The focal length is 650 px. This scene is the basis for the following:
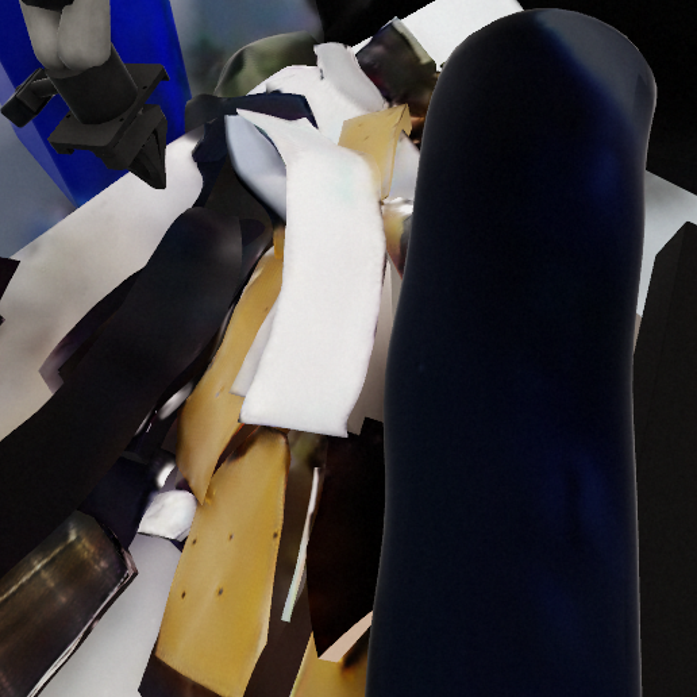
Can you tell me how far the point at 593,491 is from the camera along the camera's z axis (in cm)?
38.2

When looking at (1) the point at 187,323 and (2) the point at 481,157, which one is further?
(1) the point at 187,323

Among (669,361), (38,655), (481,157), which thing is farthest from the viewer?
(669,361)

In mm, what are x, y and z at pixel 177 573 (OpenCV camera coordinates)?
(-135, 176, 520)

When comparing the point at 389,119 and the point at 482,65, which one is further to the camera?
the point at 389,119

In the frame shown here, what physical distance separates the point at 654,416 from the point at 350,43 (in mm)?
1590

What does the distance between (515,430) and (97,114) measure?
15.86 inches

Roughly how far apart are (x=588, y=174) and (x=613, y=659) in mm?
302

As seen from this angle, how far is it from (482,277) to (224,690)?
0.33m

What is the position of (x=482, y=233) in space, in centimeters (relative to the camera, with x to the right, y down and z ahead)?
(9.2, -8.0, 44.7)

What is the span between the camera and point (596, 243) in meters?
0.44

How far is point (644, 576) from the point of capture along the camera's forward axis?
517mm

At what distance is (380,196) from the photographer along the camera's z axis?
0.62 meters

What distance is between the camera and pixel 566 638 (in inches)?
13.90

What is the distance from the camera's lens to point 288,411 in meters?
0.50

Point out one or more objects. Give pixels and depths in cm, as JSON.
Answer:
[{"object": "long white strip", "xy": [323, 365], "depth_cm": 52.7}]

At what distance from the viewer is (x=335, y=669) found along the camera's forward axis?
0.50m

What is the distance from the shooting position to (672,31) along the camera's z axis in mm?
729
